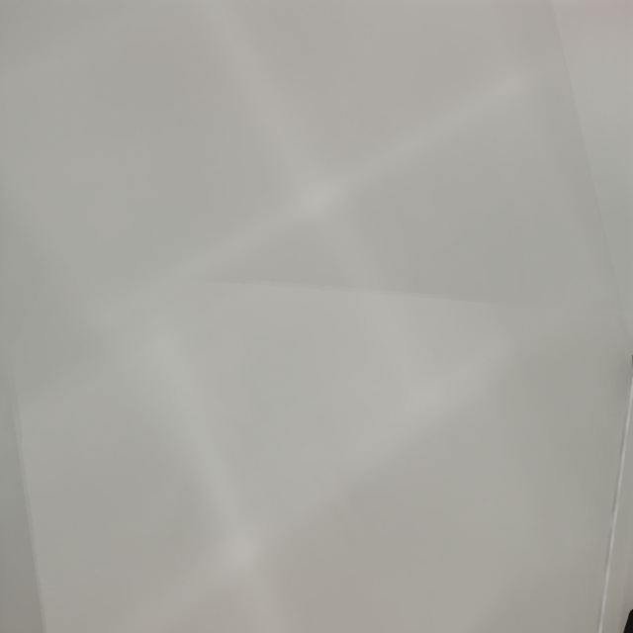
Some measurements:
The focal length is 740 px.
Pixel (570, 45) has a depth from the camera of 99 millimetres.
Pixel (615, 82) has a depth from the camera of 100 millimetres.
Pixel (584, 56) has a depth from the camera of 99 millimetres.
Pixel (605, 223) has a depth from the camera of 101 millimetres.
Pixel (624, 287) has a depth from the camera of 102 millimetres.
Pixel (585, 95) has a depth from the camera of 100 millimetres.
